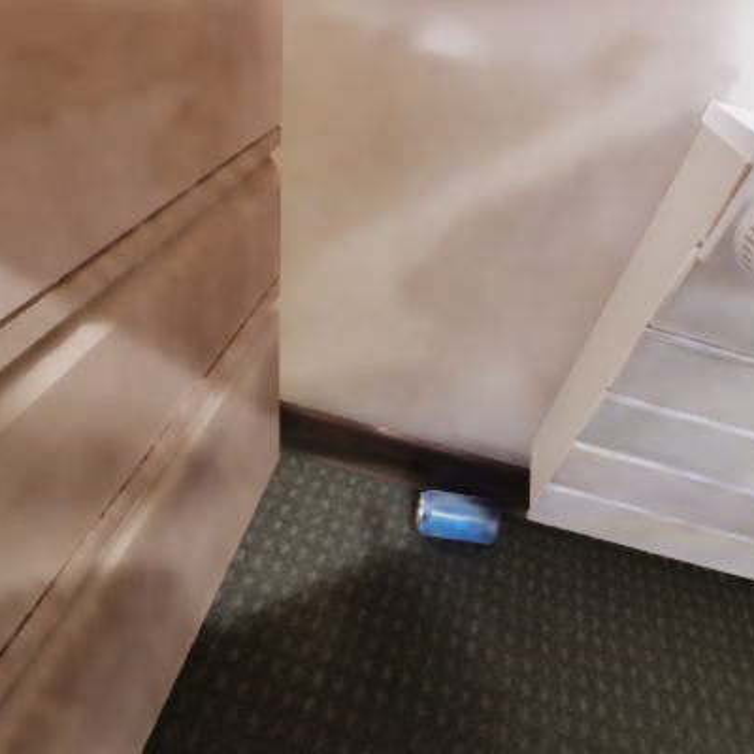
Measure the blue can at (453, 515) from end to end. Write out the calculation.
Real size ≈ 12.8 cm
Opposite edges: (414, 510), (501, 523)
Size in pixels = √((501 - 414)² + (523 - 510)²) = 88 px
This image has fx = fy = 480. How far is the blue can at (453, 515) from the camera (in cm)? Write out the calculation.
Distance from the camera = focal length · real size / size in pixels = 480 · 12.8 / 88 = 69.8 cm
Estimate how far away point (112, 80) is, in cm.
18.8
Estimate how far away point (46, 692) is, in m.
0.249
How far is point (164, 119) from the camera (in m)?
0.226
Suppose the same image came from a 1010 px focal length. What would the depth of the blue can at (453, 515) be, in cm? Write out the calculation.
Distance from the camera = focal length · real size / size in pixels = 1010 · 12.8 / 88 = 146.9 cm
